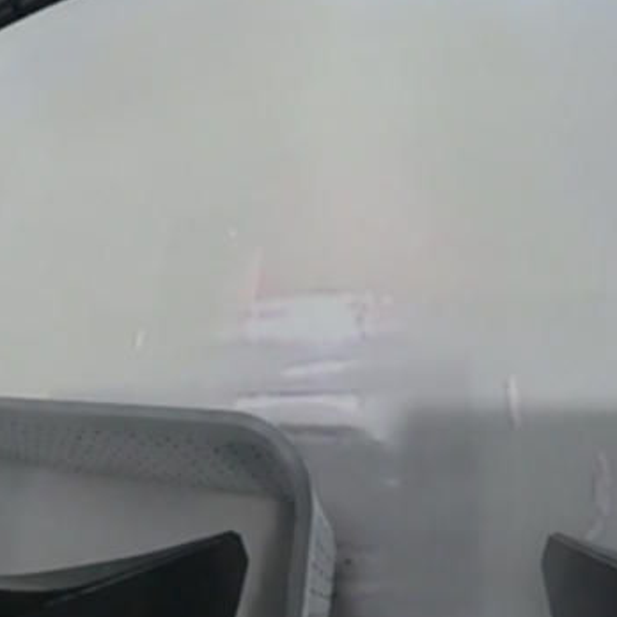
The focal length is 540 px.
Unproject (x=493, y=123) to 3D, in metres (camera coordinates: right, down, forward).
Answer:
(0.084, -0.091, 0.238)

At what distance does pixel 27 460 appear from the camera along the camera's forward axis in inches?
6.80

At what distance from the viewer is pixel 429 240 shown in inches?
8.01

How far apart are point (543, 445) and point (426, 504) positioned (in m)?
0.040

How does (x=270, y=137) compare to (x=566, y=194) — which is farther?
(x=270, y=137)

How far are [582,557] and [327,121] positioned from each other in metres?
0.234

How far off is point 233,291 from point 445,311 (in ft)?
0.270

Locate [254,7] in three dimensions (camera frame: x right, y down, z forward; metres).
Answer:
(-0.051, -0.236, 0.382)

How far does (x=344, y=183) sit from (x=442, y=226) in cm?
5.0

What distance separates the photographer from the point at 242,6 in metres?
0.390

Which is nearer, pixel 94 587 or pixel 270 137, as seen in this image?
pixel 94 587

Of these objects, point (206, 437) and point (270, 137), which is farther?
point (270, 137)

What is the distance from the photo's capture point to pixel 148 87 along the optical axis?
338 millimetres

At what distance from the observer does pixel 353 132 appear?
0.254 meters

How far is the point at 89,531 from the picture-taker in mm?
162

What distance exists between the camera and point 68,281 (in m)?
0.244

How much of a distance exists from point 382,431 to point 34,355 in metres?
0.160

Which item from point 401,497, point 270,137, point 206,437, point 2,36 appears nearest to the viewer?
point 206,437

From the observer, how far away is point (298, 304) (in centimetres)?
20.0

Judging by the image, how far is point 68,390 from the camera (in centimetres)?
20.6

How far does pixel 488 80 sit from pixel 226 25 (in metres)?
0.213

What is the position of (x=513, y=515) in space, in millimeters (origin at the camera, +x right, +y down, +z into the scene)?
(58, 59, 138)

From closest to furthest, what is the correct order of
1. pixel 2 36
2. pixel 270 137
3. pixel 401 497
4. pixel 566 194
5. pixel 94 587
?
pixel 94 587 < pixel 401 497 < pixel 566 194 < pixel 270 137 < pixel 2 36
